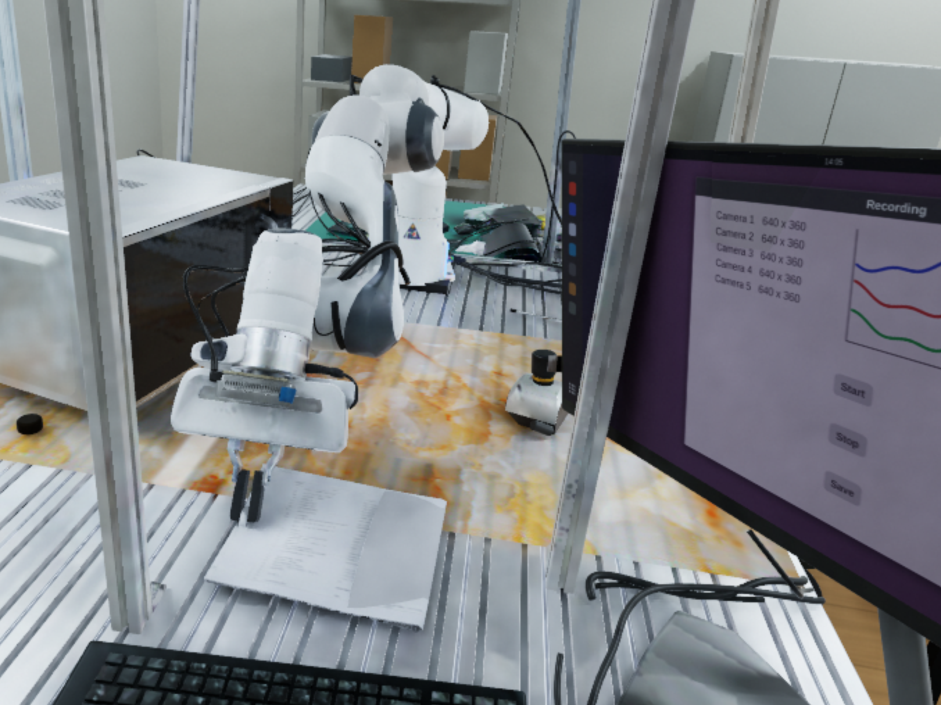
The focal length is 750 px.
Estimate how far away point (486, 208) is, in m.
2.402
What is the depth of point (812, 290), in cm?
48.8
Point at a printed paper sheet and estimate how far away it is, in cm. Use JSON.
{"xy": [392, 550], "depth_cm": 79.3}
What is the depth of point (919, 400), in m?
0.430
